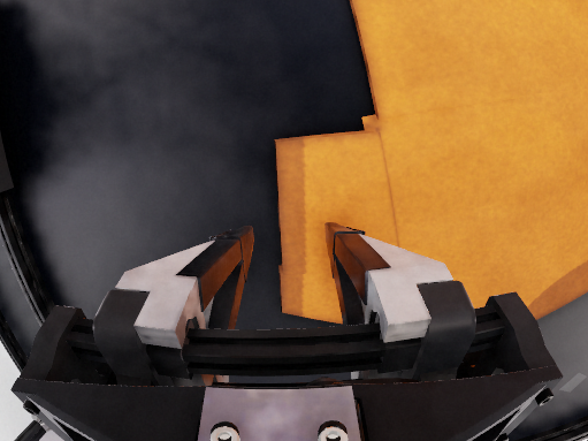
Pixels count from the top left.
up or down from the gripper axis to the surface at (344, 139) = Up
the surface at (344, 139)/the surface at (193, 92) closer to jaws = The surface at (344, 139)
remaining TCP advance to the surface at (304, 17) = 32 millimetres
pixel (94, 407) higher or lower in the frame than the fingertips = Lower
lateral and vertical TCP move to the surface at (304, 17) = 8 millimetres to the right, 103 millimetres up
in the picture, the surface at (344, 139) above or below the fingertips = Above
